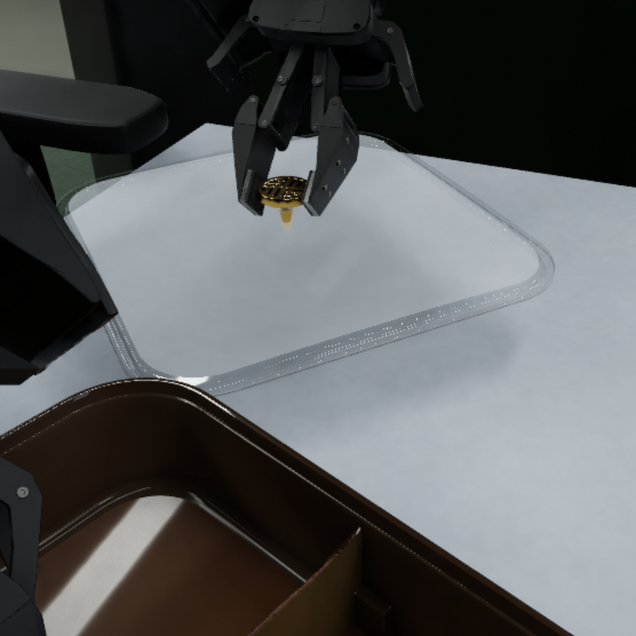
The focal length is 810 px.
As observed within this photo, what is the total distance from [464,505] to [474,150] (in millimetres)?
1461

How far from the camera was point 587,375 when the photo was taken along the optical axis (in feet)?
1.52

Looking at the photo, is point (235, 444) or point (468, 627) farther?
point (235, 444)

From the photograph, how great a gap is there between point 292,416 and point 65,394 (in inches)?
5.22

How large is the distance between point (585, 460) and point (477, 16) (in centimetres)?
137.7

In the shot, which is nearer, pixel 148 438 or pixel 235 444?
pixel 235 444

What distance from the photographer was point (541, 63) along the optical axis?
5.189ft

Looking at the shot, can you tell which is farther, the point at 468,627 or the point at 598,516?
the point at 598,516

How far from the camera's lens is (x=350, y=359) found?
1.584 ft

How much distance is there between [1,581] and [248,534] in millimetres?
139

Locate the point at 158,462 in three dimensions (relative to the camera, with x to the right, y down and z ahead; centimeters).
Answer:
(-7.2, 6.5, 36.9)

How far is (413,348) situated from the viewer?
490mm

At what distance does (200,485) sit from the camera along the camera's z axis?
1.212ft

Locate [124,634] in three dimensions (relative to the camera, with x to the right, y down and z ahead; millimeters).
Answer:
(-75, 122, 316)

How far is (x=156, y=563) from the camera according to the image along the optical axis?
13.48 inches

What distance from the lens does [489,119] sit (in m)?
1.71

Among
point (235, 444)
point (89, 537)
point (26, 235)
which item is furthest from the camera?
point (89, 537)

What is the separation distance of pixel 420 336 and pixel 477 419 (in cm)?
7.9

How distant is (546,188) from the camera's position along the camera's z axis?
66.2cm

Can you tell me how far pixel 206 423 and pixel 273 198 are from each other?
178mm

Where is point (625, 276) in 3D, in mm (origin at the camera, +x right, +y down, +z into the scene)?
(208, -28, 548)

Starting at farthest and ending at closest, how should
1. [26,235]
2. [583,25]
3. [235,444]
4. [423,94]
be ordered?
[423,94]
[583,25]
[235,444]
[26,235]

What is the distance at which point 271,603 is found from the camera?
32.5 centimetres
